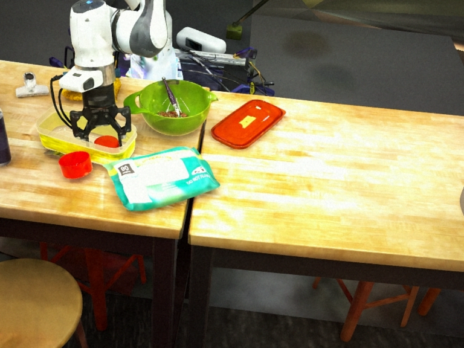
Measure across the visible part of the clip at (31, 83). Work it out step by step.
Physical size ≈ 7.1 cm
Opposite edges: (30, 71), (32, 95)
Size in the image = √((32 - 30)² + (95 - 71)²) = 24 px
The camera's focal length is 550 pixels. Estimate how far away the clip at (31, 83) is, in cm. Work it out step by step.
Depth = focal length · physical size / size in the image = 550 · 7.1 / 24 = 162.7 cm
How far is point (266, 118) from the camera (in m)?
1.534
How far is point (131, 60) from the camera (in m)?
1.746
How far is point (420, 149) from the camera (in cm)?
151.2
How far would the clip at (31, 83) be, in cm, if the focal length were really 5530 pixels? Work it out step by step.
Depth = focal length · physical size / size in the image = 5530 · 7.1 / 24 = 1636.0 cm
